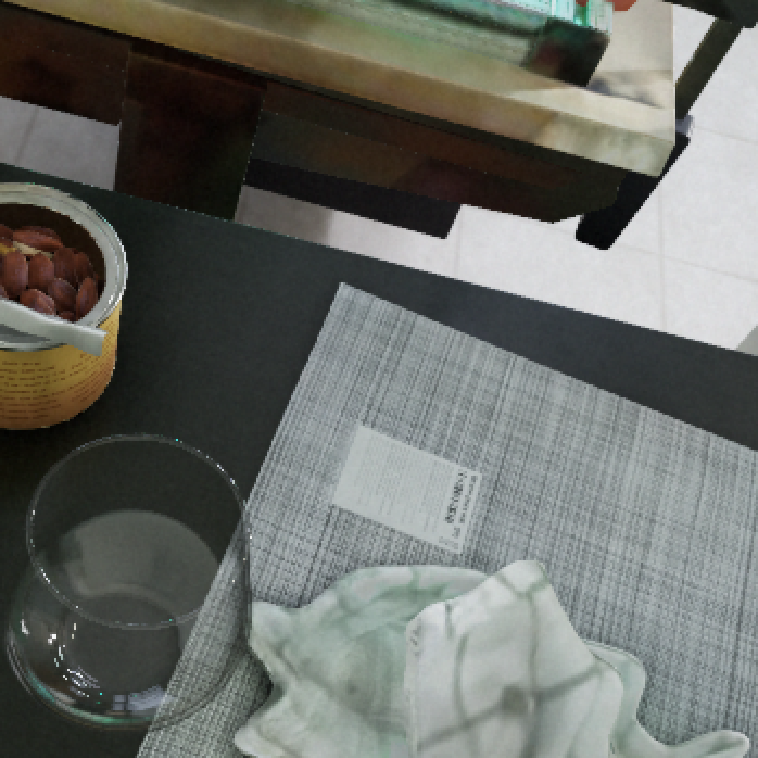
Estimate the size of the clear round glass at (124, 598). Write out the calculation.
Actual span ≈ 10.5 cm
Edge pixels: (124, 434), (124, 736)
Span in pixels = 736 − 434 = 302 px
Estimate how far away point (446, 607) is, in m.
0.40
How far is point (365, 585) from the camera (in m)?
0.47
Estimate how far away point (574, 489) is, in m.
0.53
